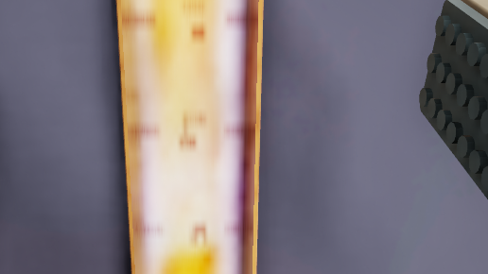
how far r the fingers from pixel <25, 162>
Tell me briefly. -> The straight-line distance between the gripper tips and pixel <25, 162> is 2.4 inches.
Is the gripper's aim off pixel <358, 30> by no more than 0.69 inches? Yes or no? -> no
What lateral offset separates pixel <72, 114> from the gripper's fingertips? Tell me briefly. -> Taken left-right from the claw, pixel <72, 114> is located 1.2 inches to the left.
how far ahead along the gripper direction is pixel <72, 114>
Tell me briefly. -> The axial distance from the jaws to pixel <72, 114> is 0.9 inches.
